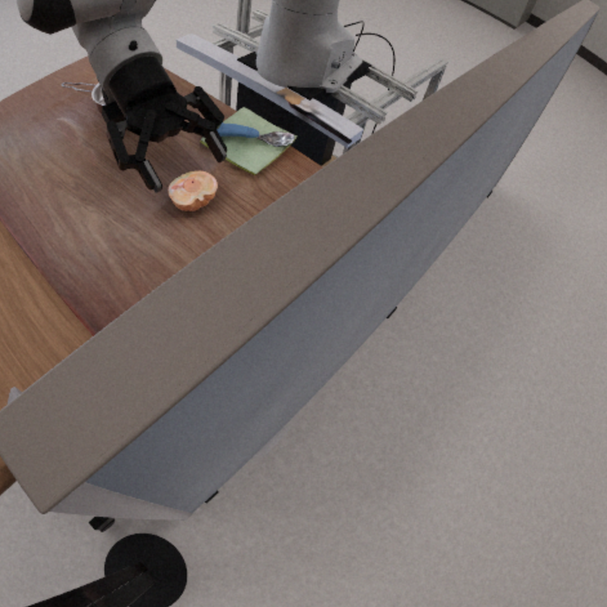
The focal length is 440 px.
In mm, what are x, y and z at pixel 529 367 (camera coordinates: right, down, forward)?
(712, 208, 1259)

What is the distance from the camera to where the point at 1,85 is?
1.50 meters

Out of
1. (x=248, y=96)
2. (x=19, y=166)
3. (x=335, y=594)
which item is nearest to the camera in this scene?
(x=19, y=166)

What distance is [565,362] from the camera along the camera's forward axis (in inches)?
50.95

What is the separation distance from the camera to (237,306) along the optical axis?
233 millimetres

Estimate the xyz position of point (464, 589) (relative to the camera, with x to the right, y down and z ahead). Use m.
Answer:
(0.423, 0.727, 0.912)

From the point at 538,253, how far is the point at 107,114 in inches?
60.29

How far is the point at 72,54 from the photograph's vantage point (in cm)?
167.5

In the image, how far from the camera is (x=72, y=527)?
0.83 meters

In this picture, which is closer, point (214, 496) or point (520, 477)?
point (214, 496)

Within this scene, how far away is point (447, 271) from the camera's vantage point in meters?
1.38

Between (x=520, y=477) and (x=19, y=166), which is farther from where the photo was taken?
(x=520, y=477)

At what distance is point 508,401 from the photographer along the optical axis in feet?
3.91

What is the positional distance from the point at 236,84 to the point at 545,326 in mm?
1536

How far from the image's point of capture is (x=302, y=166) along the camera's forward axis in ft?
1.99

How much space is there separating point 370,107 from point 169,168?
0.36 m

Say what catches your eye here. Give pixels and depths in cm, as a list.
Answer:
- green towel (244, 151): 59.3 cm
- orange halved fruit (188, 191): 51.1 cm

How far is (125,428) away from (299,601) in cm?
91.2
